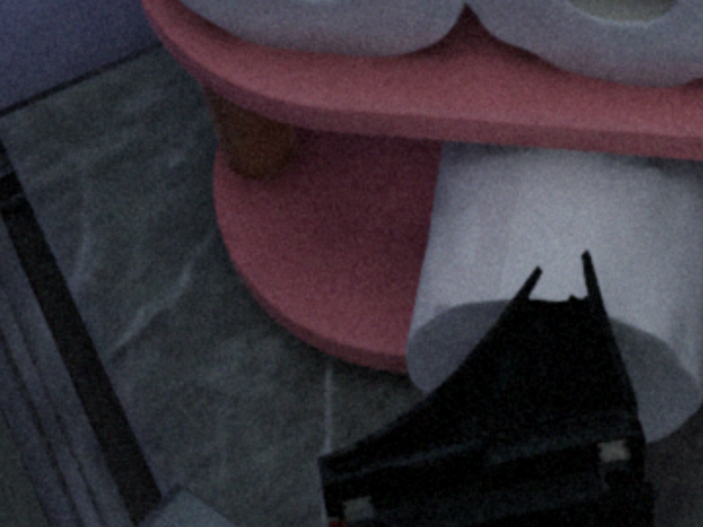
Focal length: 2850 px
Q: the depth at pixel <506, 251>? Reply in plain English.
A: Roughly 925 millimeters.
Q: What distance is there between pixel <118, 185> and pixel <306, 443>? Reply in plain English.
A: Straight line: 149 millimeters.
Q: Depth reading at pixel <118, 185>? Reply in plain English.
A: Depth: 1175 millimeters.
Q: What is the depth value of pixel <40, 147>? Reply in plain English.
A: Pixel <40, 147> sits about 1190 millimeters away.
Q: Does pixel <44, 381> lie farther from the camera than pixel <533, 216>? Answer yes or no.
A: yes
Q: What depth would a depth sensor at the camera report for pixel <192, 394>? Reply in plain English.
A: Looks like 1116 millimeters.
